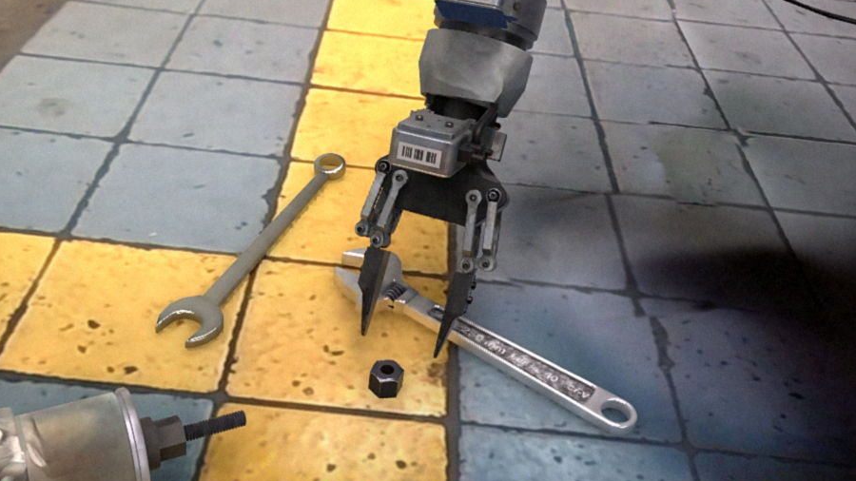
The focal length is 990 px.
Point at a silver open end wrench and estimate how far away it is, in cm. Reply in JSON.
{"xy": [209, 323], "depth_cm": 70.2}
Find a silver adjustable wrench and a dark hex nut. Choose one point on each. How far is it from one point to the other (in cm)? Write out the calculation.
Silver adjustable wrench: at (471, 337), depth ~ 71.6 cm
Dark hex nut: at (384, 380), depth ~ 66.1 cm
Difference across the image ~ 6.4 cm
Depth difference = 71.6 - 66.1 = 5.5 cm
Distance = sqrt(difference across the image**2 + depth difference**2) = sqrt(6.4**2 + 5.5**2) = 8.4 cm
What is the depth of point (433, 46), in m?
0.666
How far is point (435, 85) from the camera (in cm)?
66.3
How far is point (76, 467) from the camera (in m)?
0.517
